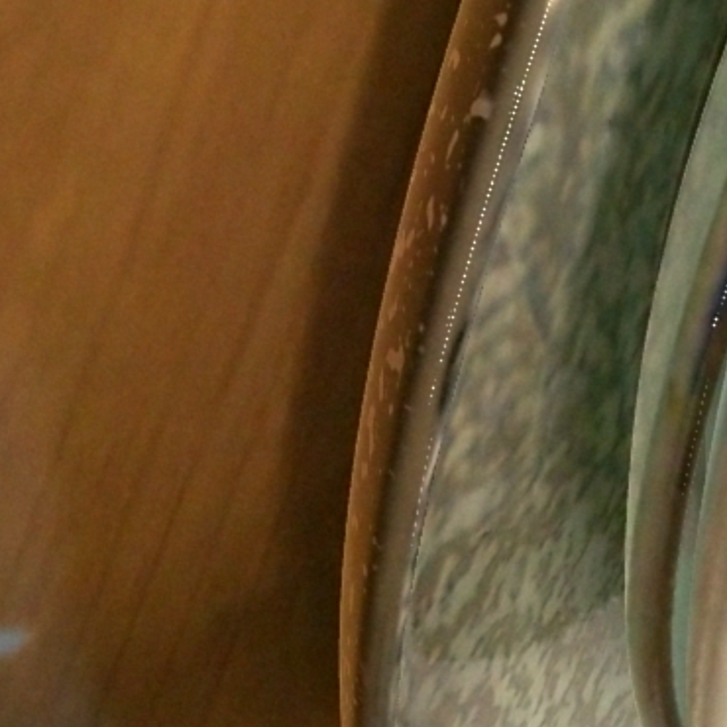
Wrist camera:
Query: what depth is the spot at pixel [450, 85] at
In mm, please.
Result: 112 millimeters
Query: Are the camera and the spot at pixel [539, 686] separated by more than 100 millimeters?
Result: Yep
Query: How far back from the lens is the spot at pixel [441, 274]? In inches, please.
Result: 4.3 inches
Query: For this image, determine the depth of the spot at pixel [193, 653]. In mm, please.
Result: 142 millimeters
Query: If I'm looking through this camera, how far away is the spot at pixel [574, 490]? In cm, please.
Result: 18.5 centimeters
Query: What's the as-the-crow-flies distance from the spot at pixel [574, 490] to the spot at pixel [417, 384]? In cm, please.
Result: 7.8 centimeters
